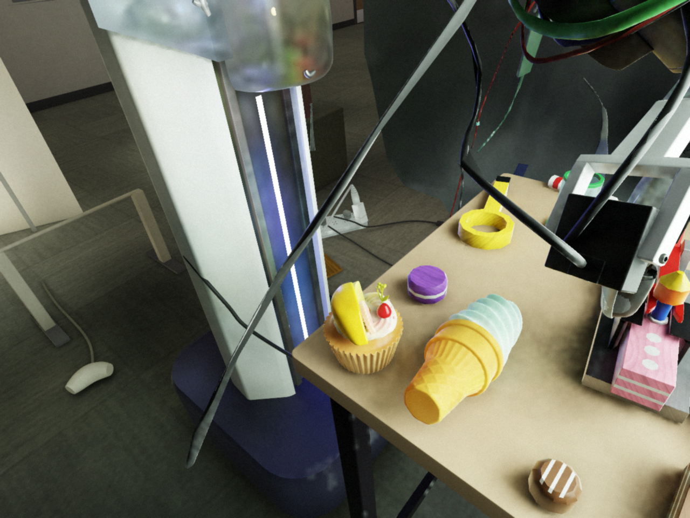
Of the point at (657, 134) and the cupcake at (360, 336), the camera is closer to the point at (657, 134).
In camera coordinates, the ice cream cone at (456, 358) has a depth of 288 mm.
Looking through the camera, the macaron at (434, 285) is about 393 mm away.
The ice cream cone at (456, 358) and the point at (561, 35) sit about 201 mm from each other.
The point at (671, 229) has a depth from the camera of 147 mm.
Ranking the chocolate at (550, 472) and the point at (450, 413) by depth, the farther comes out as the point at (450, 413).
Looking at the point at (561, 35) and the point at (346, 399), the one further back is the point at (346, 399).
